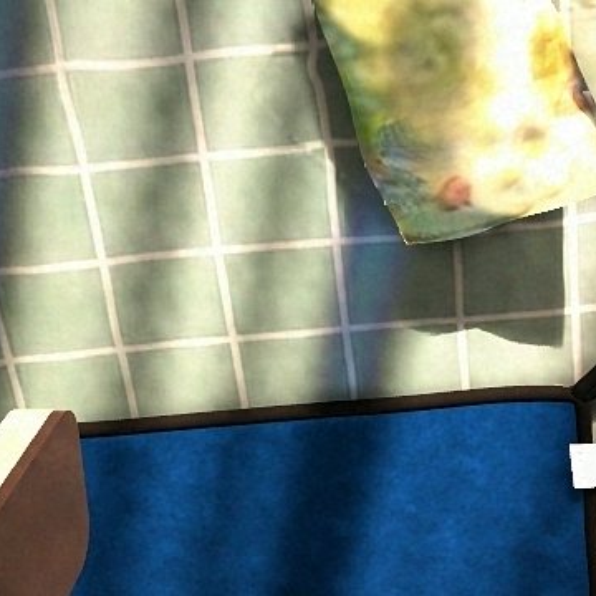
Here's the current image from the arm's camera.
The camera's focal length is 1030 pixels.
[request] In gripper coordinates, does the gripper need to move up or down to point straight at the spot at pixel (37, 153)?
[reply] down
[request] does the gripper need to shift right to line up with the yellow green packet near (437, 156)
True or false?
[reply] True
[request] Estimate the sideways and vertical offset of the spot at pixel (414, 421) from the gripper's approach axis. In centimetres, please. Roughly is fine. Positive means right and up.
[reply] (1, -13)
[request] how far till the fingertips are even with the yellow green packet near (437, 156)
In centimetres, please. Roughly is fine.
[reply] 25
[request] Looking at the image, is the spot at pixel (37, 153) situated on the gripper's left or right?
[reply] left
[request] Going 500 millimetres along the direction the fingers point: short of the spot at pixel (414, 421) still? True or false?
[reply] False
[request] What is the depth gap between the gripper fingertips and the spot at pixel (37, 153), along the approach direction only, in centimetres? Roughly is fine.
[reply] 27
